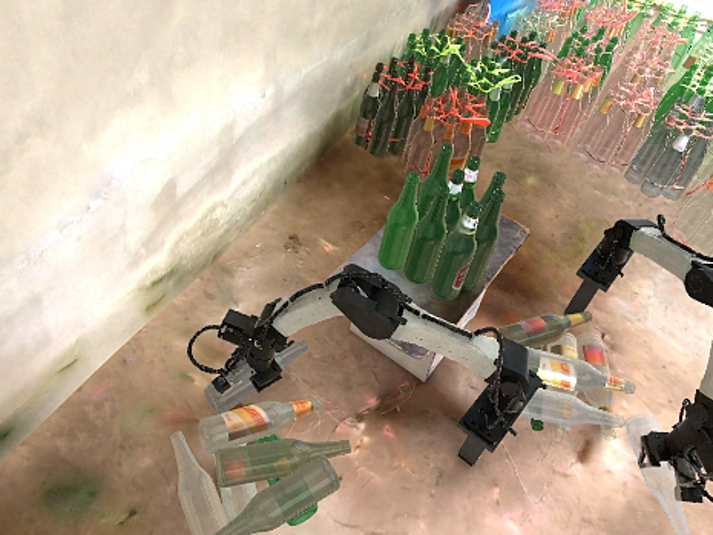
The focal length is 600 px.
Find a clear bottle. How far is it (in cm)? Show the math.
Pixel: (253, 422)
Opposite edges: (200, 438), (321, 401)
Span in pixels = √((321 − 200)² + (438 − 401)²) = 127 px
Physical span ≈ 27.5 cm
Depth = focal length × physical span / span in pixels = 600 × 27.5 / 127 = 129.9 cm
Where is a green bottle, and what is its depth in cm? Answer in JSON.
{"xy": [419, 247], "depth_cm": 133.9}
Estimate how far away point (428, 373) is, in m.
1.473
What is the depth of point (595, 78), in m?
2.194
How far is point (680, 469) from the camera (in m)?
1.266
